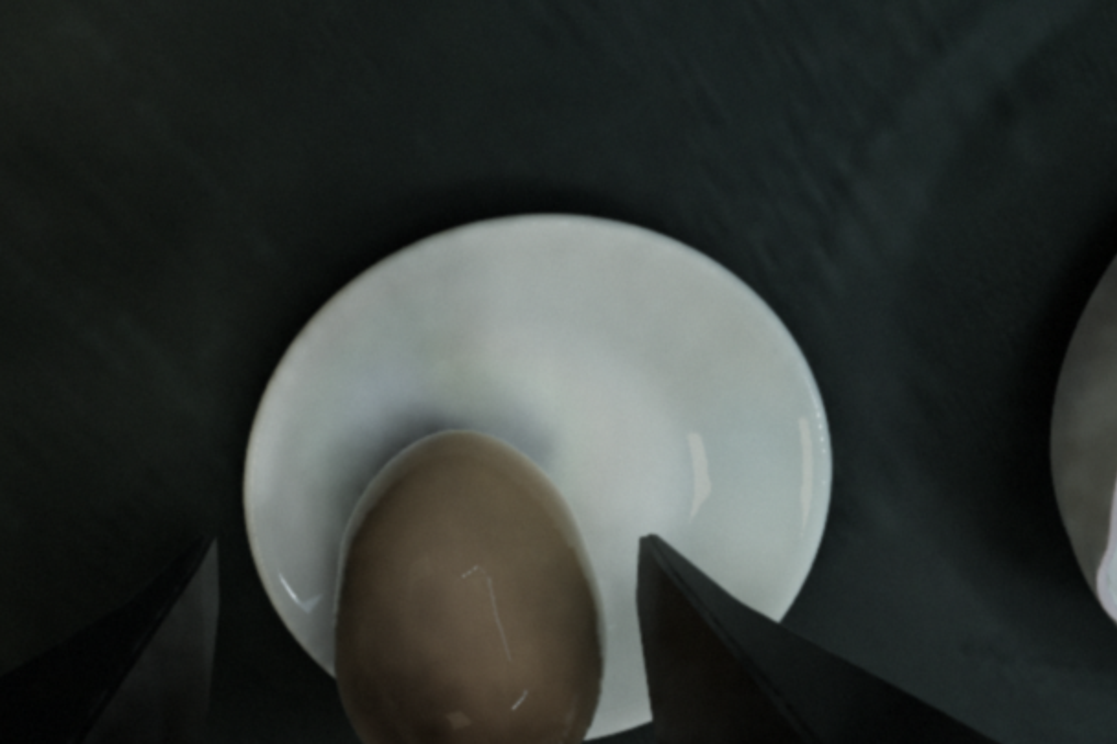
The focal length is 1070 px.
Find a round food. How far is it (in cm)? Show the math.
Location: (430, 678)
Edge pixels: (334, 618), (605, 618)
Span in pixels = 605 − 334 = 271 px
Physical span ≈ 4.2 cm
Distance = focal length × physical span / span in pixels = 1070 × 4.2 / 271 = 16.6 cm
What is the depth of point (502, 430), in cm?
18.6
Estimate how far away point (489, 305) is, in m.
0.17
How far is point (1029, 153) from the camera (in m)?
0.17
